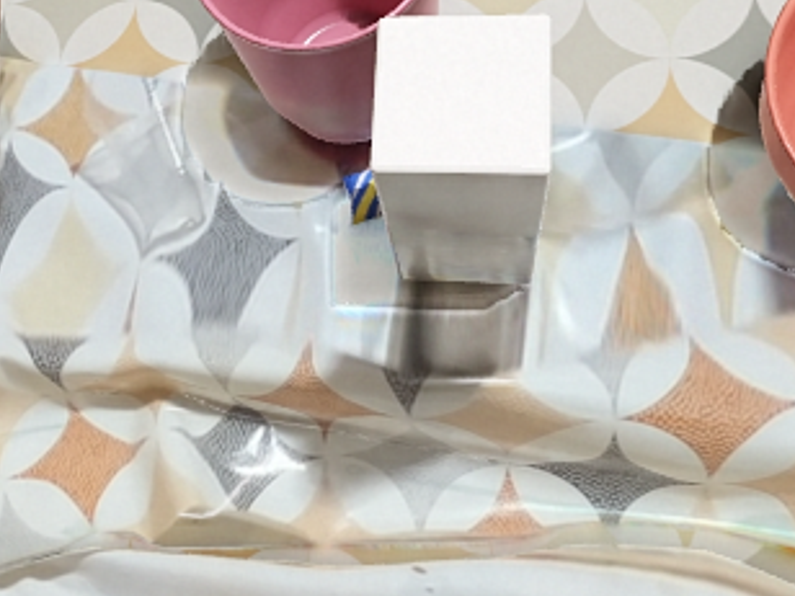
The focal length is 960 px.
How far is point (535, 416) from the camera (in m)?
0.460
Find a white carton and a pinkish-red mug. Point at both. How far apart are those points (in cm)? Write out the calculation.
White carton: pixel (432, 117), depth ≈ 39.7 cm
Pinkish-red mug: pixel (318, 3), depth ≈ 59.3 cm
Gap in the image plane ≈ 10.7 cm
Depth gap = 59.3 - 39.7 = 19.6 cm
Distance = sqrt(gap in the image plane^2 + depth gap^2) = sqrt(10.7^2 + 19.6^2) = 22.3 cm
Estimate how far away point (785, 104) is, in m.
0.527
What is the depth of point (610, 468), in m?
0.484
